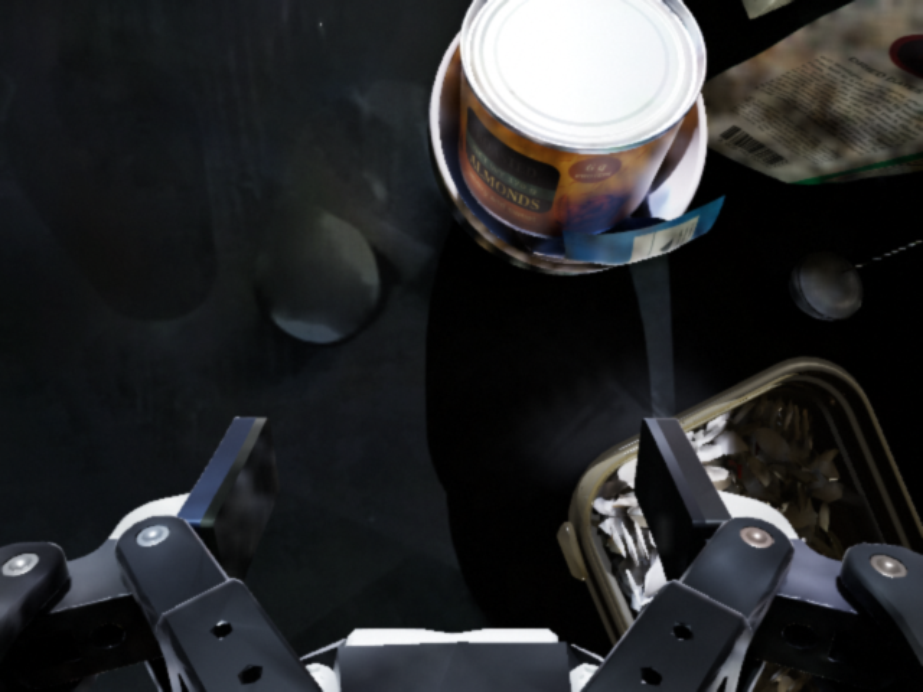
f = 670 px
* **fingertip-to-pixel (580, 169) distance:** 109 millimetres
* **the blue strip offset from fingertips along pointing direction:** 98 millimetres
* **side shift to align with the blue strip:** right by 52 millimetres
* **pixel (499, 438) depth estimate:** 321 millimetres
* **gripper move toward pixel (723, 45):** right by 137 millimetres / up by 84 millimetres / forward by 235 millimetres
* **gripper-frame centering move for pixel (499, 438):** right by 20 millimetres / down by 88 millimetres
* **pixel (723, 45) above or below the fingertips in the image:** above
